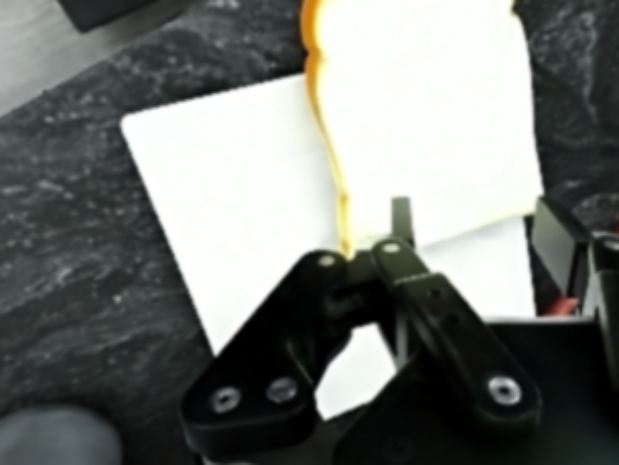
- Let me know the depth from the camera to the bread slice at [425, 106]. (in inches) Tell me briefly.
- Close to 7.0 inches.
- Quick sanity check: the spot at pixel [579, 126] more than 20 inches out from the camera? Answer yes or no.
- No.
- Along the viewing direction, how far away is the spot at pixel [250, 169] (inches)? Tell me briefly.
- It's roughly 8.2 inches from the lens.
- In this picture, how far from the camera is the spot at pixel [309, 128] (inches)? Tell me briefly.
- Maybe 7.9 inches.
